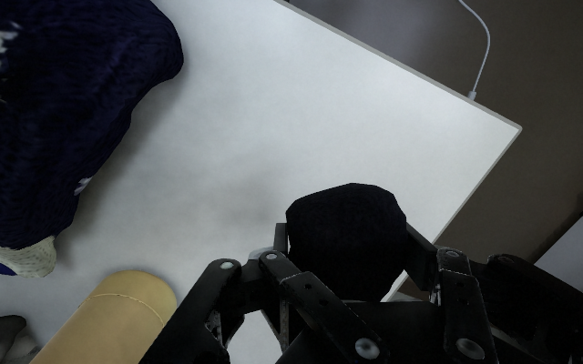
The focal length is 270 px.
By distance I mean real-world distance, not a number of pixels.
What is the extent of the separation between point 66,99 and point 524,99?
4.946ft

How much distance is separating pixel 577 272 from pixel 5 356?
185.6 cm

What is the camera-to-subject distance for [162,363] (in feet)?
0.219

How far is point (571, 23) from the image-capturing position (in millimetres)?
1022

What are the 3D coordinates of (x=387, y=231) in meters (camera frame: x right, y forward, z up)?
(0.045, 0.125, -0.023)

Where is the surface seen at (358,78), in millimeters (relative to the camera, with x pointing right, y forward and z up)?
(60, 238, 92)

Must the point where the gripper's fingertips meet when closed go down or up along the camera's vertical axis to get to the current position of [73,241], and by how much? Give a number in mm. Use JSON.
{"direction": "down", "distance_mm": 37}

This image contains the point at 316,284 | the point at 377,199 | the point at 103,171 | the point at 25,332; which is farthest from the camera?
the point at 25,332

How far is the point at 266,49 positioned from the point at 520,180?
1521 millimetres

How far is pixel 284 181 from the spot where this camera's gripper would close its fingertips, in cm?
11.8

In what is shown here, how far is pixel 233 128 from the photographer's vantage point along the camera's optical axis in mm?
256

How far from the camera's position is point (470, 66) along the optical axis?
1.082 m

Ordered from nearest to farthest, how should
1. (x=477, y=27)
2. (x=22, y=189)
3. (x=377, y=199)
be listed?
1. (x=377, y=199)
2. (x=22, y=189)
3. (x=477, y=27)

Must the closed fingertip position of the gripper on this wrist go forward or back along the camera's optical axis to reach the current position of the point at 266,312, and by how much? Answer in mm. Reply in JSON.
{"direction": "back", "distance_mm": 54}

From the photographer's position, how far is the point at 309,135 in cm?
25.8

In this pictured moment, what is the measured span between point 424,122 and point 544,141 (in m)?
1.385

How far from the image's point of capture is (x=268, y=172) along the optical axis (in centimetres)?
27.2

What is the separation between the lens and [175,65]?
215 mm

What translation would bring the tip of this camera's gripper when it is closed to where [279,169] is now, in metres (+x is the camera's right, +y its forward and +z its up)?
(-0.042, 0.103, 0.044)

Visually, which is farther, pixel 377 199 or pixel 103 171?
pixel 103 171

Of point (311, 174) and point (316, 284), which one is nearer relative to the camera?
point (316, 284)

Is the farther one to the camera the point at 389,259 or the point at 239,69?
the point at 239,69

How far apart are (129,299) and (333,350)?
0.935ft

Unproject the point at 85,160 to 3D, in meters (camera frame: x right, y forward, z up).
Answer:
(-0.168, 0.218, 0.017)

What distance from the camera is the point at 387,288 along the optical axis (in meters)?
0.132

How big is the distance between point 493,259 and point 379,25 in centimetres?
114.5

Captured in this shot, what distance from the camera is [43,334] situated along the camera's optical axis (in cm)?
36.2
